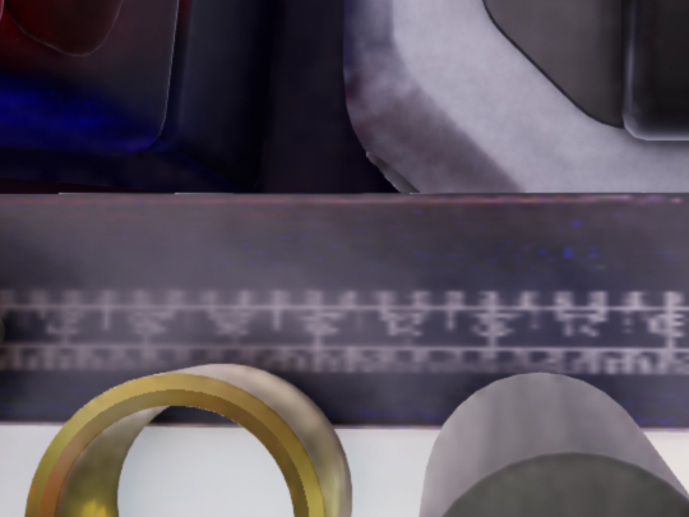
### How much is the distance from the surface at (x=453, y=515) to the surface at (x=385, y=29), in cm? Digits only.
60.5

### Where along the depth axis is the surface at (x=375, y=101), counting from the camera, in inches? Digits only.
30.6

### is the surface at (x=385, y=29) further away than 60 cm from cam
yes

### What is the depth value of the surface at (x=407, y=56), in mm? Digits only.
742

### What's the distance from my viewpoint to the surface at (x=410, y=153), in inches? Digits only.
31.0

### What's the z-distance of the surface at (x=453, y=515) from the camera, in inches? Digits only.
7.1

